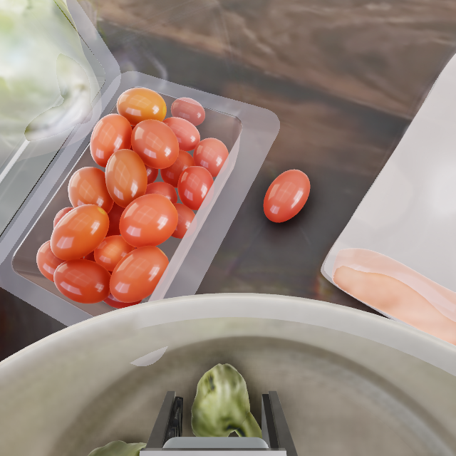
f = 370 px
Input: if the hand moves 4.2 cm straight ahead, does it still fall short of the orange-red cherry tomato at (x=142, y=263)
Yes or no?
Output: No.
Input: Advance the TCP 20 cm along its approach direction: would it remain short of the green lettuce? Yes or no?
Output: No.
Input: to point at the orange-red cherry tomato at (x=142, y=263) how must the gripper move in left right and up down
Output: The offset is 4 cm to the left and 6 cm up.
Input: On the wrist camera, does the arm need to shift up or down to be pointed dead at the green lettuce?
Output: Up, in the camera frame.
Input: How much should the end effector move right or left, up or down, and forward or back to get to the carrot at (x=385, y=286)?
Output: Head 8 cm to the right, 6 cm up and 1 cm forward.
Input: Which way should you move, and how far in each direction, so you point directly at the point at (x=261, y=63)?
Output: Jog 3 cm to the right and 19 cm up.
Input: How far in front of the end effector tip, along its axis, is the point at (x=116, y=376)?
Output: 1 cm.
Input: Compute the x-y correction (end-effector frame, no approach) needed to point the gripper at the point at (x=311, y=136).
Output: Jog 6 cm to the right and 13 cm up.
